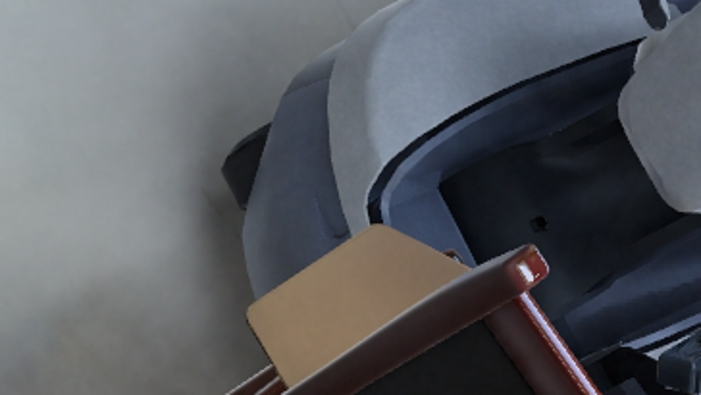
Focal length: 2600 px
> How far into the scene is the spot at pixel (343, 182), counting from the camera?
8.5ft
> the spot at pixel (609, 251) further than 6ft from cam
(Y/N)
Y
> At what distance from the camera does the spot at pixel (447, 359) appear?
6.1ft
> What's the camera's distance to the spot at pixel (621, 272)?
9.0ft
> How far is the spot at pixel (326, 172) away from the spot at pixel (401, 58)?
0.5ft
